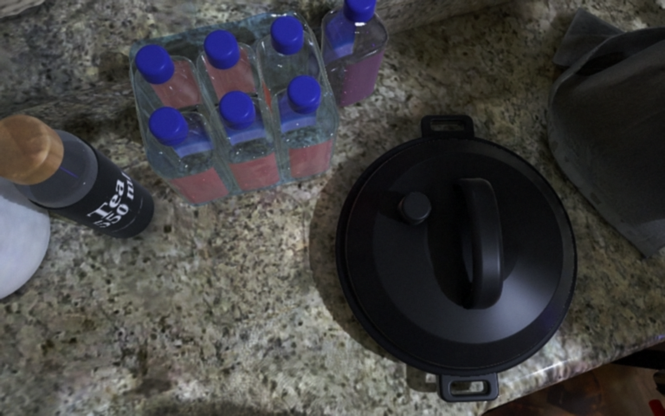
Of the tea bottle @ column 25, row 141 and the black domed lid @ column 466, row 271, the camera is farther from the black domed lid.
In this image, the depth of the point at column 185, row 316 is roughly 56.4 cm.
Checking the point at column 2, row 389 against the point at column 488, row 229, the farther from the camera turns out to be the point at column 2, row 389.
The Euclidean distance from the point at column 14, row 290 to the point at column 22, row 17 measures 29.6 cm.
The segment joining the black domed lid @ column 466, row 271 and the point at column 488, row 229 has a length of 6.0 cm.
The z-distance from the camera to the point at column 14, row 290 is 55.5 cm.
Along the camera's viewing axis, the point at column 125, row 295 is 56.6 cm out.
